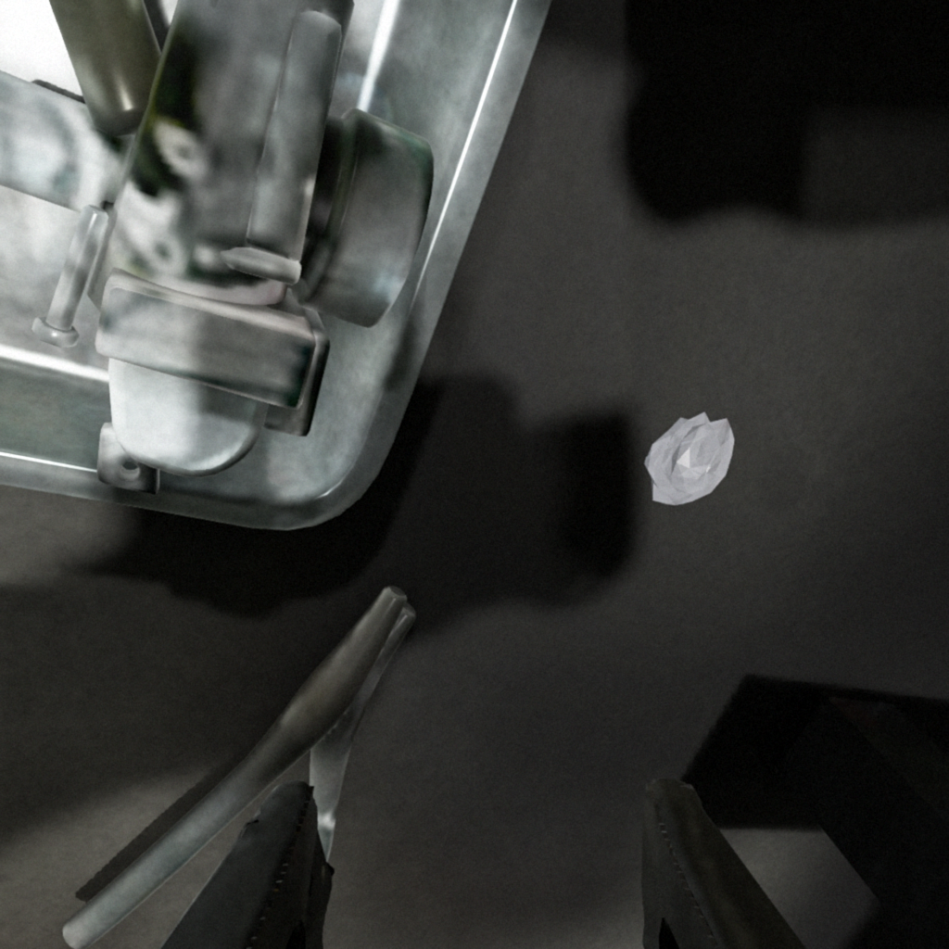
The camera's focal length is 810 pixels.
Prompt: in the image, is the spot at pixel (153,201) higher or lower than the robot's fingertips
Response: higher

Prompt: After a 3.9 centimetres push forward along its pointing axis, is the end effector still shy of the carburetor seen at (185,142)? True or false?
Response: true

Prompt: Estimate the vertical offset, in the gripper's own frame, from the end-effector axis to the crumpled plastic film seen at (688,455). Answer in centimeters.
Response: 3.9 down

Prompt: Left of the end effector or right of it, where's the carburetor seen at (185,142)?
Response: left

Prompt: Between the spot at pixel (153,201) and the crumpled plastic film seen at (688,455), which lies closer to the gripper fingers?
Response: spot at pixel (153,201)

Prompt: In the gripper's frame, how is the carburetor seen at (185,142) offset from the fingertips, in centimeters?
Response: 5.2 to the left / 6.4 up / 9.0 forward

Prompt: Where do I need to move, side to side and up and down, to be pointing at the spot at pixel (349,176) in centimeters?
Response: 2.5 to the left / 5.5 up

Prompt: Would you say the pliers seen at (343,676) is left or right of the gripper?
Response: left

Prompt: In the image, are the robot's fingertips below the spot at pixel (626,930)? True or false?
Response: false

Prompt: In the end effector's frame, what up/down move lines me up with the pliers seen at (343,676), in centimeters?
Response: 10.2 down

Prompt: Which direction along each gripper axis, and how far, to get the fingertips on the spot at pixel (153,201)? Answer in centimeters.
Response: 5.9 to the left / 5.4 up / 8.8 forward

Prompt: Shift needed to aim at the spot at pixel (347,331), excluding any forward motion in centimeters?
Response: 3.4 to the left / 1.1 up

